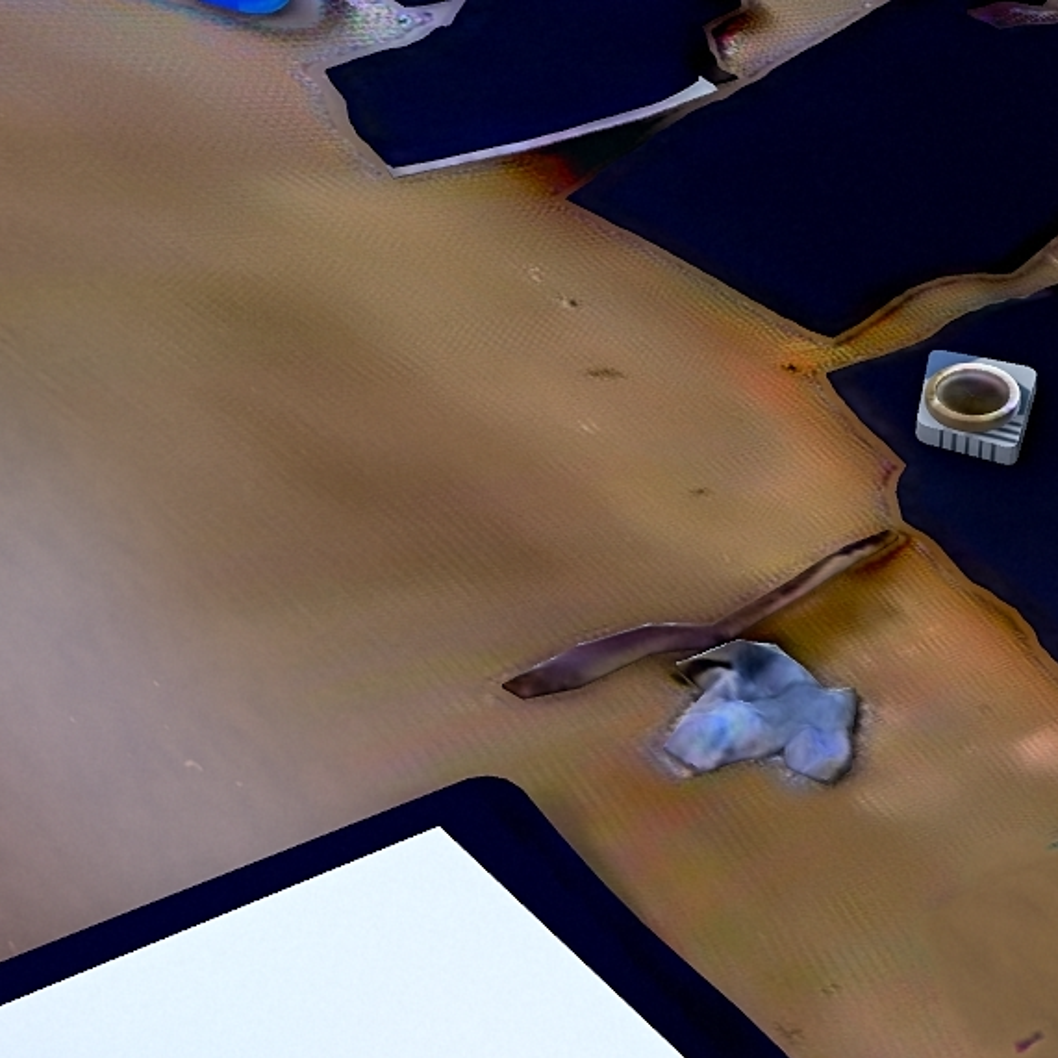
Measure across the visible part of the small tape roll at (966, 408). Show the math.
Real size ~ 5.3 cm
Edge pixels: (924, 397), (1020, 397)
Size in pixels = 1020 - 924 = 96 px
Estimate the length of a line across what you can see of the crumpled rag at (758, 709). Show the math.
Real size ~ 8.4 cm
Edge pixels: (695, 703), (854, 719)
Size in pixels = sqrt((854 - 695)**2 + (719 - 703)**2) = 160 px
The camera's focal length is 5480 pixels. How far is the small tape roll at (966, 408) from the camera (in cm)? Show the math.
Distance = focal length * real size / size in pixels = 5480 * 5.3 / 96 = 302.5 cm
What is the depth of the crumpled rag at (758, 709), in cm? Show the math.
Distance = focal length * real size / size in pixels = 5480 * 8.4 / 160 = 287.7 cm
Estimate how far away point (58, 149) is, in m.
3.234
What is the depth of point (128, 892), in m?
2.761
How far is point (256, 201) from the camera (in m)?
3.200
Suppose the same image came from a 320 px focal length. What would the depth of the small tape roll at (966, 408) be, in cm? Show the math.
Distance = focal length * real size / size in pixels = 320 * 5.3 / 96 = 17.7 cm
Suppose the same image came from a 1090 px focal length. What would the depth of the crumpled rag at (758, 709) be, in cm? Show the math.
Distance = focal length * real size / size in pixels = 1090 * 8.4 / 160 = 57.2 cm
